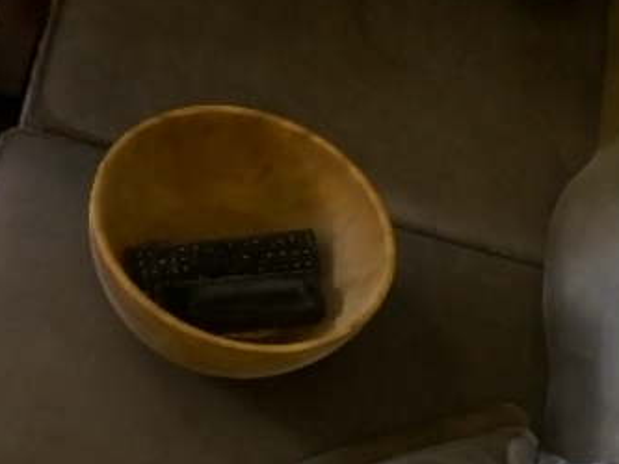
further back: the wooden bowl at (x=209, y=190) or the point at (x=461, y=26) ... The point at (x=461, y=26).
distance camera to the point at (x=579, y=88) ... 210 centimeters.
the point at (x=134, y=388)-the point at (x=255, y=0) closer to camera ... The point at (x=134, y=388).
